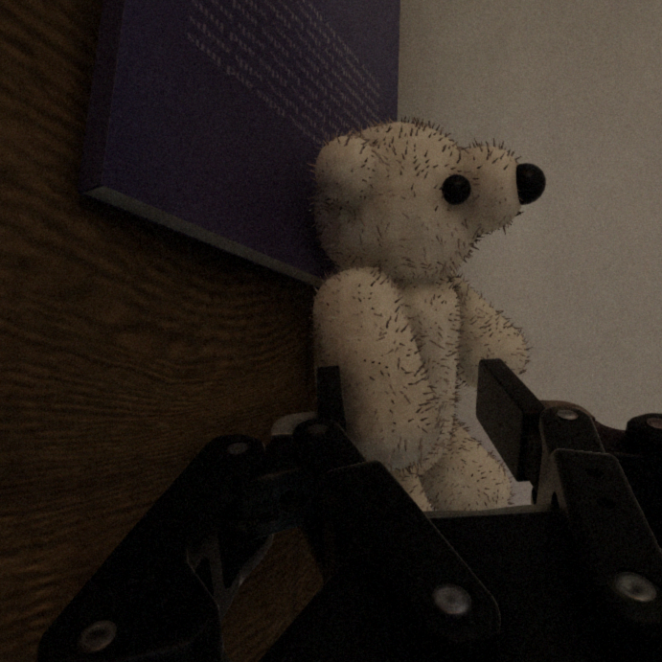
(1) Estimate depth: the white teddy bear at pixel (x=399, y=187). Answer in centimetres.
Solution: approx. 16.6 centimetres
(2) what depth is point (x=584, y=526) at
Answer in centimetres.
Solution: approx. 8.0 centimetres
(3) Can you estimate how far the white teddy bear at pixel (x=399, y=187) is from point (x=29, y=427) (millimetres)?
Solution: approx. 125 millimetres
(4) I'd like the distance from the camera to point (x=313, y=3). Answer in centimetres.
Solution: approx. 20.8 centimetres
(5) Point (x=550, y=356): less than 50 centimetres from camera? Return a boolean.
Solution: true
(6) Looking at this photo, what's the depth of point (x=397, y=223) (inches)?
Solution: approx. 6.6 inches
